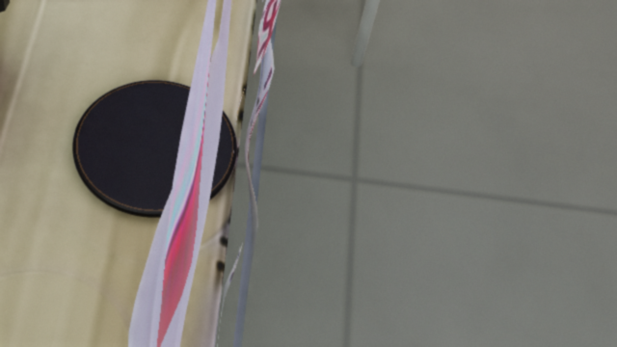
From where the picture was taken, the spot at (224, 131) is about 74.7 cm away.
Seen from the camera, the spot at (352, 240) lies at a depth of 158.1 cm.
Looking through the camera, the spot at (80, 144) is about 72.7 cm away.
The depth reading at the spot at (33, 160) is 72.2 cm.
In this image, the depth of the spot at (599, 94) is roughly 179.6 cm.
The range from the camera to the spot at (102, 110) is 74.4 cm.
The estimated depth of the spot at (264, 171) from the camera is 162.6 cm.
